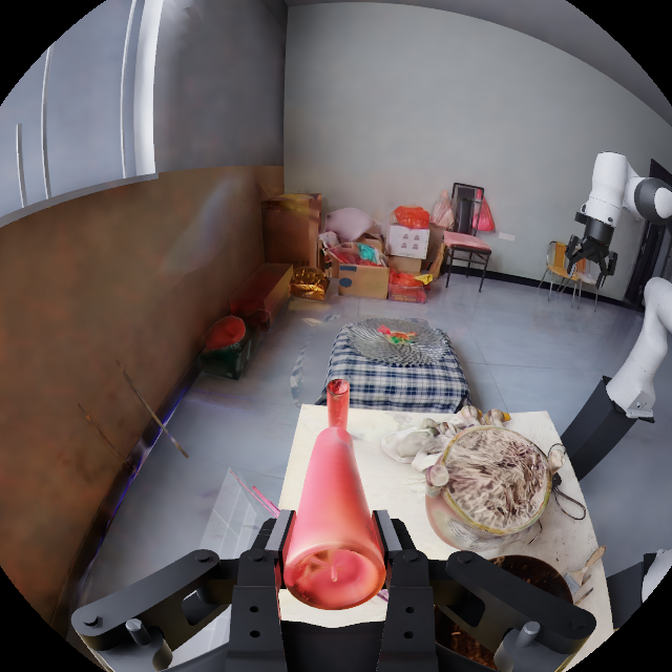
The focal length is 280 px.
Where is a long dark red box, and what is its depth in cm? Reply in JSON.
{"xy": [267, 280], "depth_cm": 188.9}
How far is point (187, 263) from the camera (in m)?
1.203
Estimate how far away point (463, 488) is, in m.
0.279
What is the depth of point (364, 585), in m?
0.076
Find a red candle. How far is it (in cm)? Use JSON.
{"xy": [328, 548], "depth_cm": 7.5}
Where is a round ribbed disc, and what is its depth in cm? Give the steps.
Location: (408, 350)
Edge pixels: (347, 332), (448, 349)
Span in the image = √((448 - 347)² + (349 - 332)²) = 102 px
Real span ≈ 48.0 cm
Distance = focal length × real span / span in the image = 280 × 48.0 / 102 = 131.8 cm
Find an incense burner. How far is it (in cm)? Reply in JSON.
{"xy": [492, 461], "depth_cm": 29.0}
